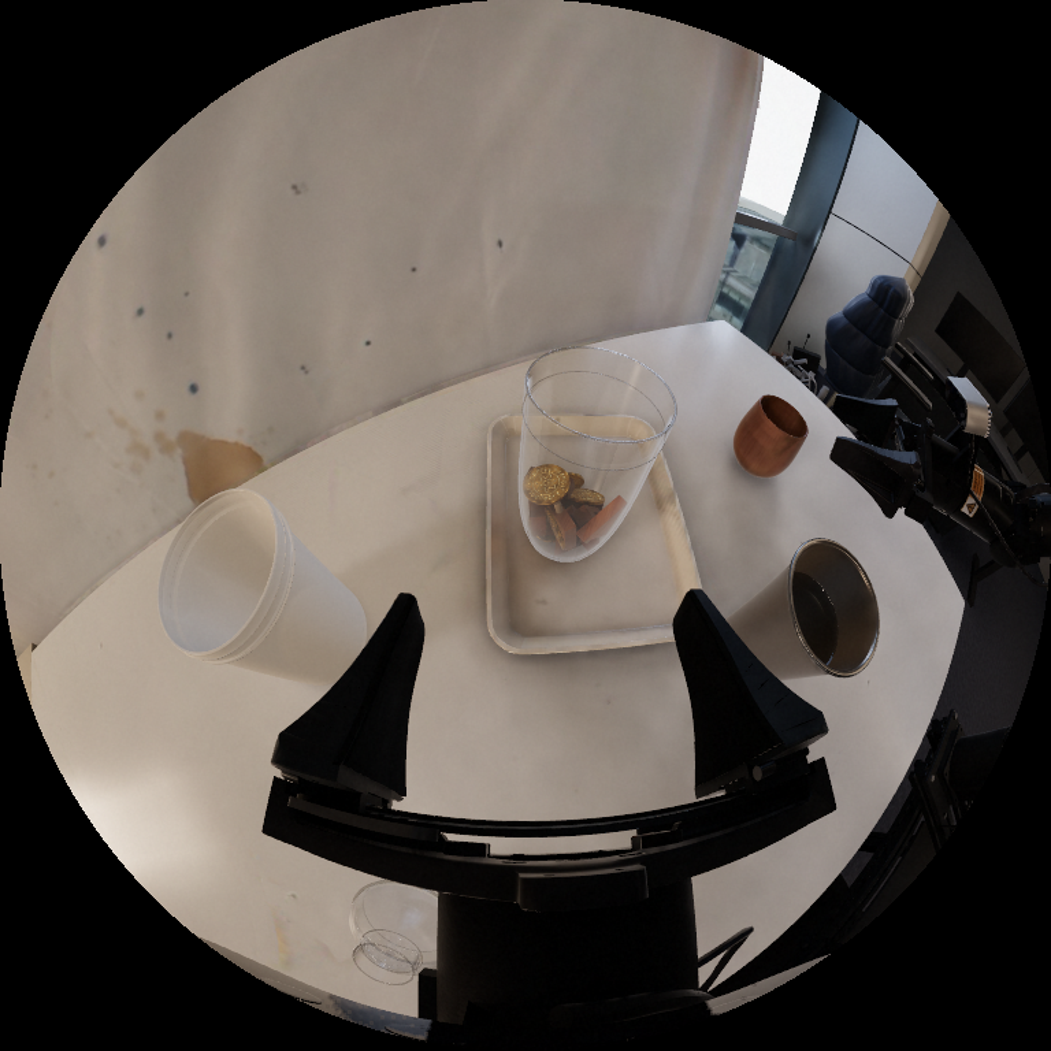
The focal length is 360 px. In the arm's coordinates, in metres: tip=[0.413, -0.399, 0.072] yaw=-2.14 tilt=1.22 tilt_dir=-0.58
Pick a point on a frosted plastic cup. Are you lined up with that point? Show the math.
Frosted plastic cup: pixel (260, 568)
Spot straight below the gripper: (533, 665)
Offset right in the picture ≈ -0.210 m
Offset up in the picture ≈ 0.047 m
Picture right, in the arm's axes = (cos(yaw), sin(yaw)) = (cos(-2.14), sin(-2.14)) = (-0.539, -0.842)
Picture up, in the arm's axes = (-sin(yaw), cos(yaw)) = (0.842, -0.539)
Move = offset right · picture right + offset up · picture up = -0.210 · (-0.539, -0.842) + 0.047 · (0.842, -0.539) = (0.153, 0.151) m
New position = tip + move = (0.413, -0.399) + (0.153, 0.151) = (0.566, -0.248) m
Length of the move = √(0.153² + 0.151²) = 0.215 m
Lined up (within 0.02 m)? 0.215 ≥ 0.02, so no
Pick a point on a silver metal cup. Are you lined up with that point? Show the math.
Silver metal cup: pixel (816, 600)
Spot straight below the gripper: (533, 665)
Offset right in the picture ≈ 0.198 m
Offset up in the picture ≈ 0.014 m
Picture right, in the arm's axes = (cos(yaw), sin(yaw)) = (cos(-2.14), sin(-2.14)) = (-0.539, -0.842)
Picture up, in the arm's axes = (-sin(yaw), cos(yaw)) = (0.842, -0.539)
Move = offset right · picture right + offset up · picture up = 0.198 · (-0.539, -0.842) + 0.014 · (0.842, -0.539) = (-0.095, -0.174) m
New position = tip + move = (0.413, -0.399) + (-0.095, -0.174) = (0.318, -0.573) m
Length of the move = √((-0.095)² + (-0.174)²) = 0.198 m
Lined up (within 0.02 m)? 0.198 ≥ 0.02, so no
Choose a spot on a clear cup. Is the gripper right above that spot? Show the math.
Clear cup: pixel (575, 424)
Spot straight below the gripper: (533, 665)
Offset right in the picture ≈ 0.029 m
Offset up in the picture ≈ 0.159 m
Picture right, in the arm's axes = (cos(yaw), sin(yaw)) = (cos(-2.14), sin(-2.14)) = (-0.539, -0.842)
Picture up, in the arm's axes = (-sin(yaw), cos(yaw)) = (0.842, -0.539)
Move = offset right · picture right + offset up · picture up = 0.029 · (-0.539, -0.842) + 0.159 · (0.842, -0.539) = (0.118, -0.110) m
New position = tip + move = (0.413, -0.399) + (0.118, -0.110) = (0.531, -0.509) m
Length of the move = √(0.118² + (-0.110)²) = 0.161 m
Lined up (within 0.02 m)? 0.161 ≥ 0.02, so no
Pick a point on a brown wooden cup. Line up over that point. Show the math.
Brown wooden cup: pixel (783, 426)
Spot straight below the gripper: (533, 665)
Offset right in the picture ≈ 0.295 m
Offset up in the picture ≈ 0.231 m
Picture right, in the arm's axes = (cos(yaw), sin(yaw)) = (cos(-2.14), sin(-2.14)) = (-0.539, -0.842)
Picture up, in the arm's axes = (-sin(yaw), cos(yaw)) = (0.842, -0.539)
Move = offset right · picture right + offset up · picture up = 0.295 · (-0.539, -0.842) + 0.231 · (0.842, -0.539) = (0.035, -0.373) m
New position = tip + move = (0.413, -0.399) + (0.035, -0.373) = (0.448, -0.772) m
Length of the move = √(0.035² + (-0.373)²) = 0.375 m
Lined up to begin with (within 0.02 m)? 0.375 ≥ 0.02, so no
